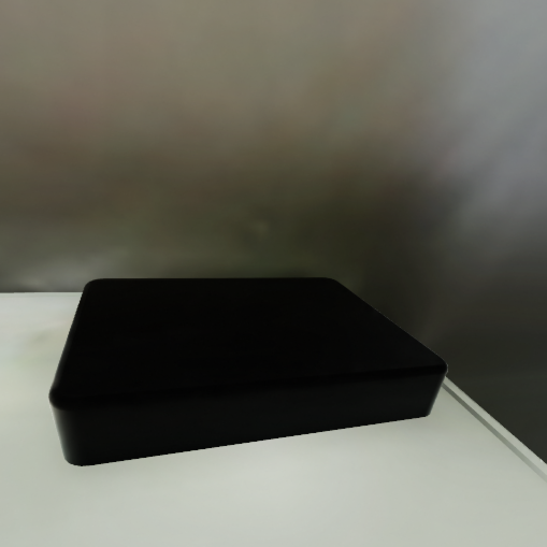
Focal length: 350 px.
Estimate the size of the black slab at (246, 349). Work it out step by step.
Real span ~ 15.9 cm
Edges: (53, 378), (400, 327)
Span in pixels = sqrt((400 - 53)**2 + (378 - 327)**2) = 351 px
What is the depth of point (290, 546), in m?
0.115
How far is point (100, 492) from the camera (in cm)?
12.3
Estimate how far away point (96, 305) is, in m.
0.173
